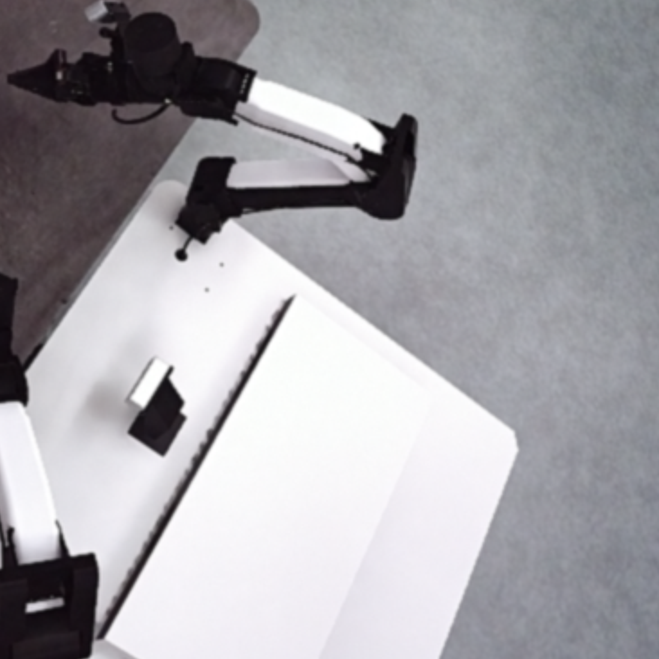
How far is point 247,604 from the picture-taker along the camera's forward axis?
143.5 cm

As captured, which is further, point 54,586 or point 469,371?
point 469,371

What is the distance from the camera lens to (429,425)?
1696 mm

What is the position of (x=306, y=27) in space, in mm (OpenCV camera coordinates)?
(-58, -781, 2776)

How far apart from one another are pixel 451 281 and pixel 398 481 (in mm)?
1205

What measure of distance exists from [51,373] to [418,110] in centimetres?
170.6

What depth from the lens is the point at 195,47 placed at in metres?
1.677

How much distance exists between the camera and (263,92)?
4.209 feet

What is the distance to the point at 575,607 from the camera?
8.787ft

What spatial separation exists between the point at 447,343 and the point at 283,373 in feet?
3.978

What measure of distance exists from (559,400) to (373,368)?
132.5cm

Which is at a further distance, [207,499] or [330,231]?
[330,231]

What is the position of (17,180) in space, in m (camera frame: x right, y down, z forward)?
(-0.427, -0.203, 1.474)

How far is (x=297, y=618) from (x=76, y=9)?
36.70 inches

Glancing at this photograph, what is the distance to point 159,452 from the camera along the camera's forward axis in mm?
1462

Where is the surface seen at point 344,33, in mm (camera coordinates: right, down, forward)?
(40, -784, 2834)

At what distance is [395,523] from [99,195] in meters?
0.644

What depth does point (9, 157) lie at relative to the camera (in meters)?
1.479

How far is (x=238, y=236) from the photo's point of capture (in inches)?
63.84

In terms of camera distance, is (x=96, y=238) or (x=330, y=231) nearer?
(x=96, y=238)

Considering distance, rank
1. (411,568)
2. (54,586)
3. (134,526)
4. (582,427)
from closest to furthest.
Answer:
(54,586) → (134,526) → (411,568) → (582,427)

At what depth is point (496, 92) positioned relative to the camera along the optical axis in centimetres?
304.7

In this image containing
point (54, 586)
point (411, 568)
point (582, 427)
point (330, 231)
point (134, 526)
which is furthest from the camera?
point (582, 427)
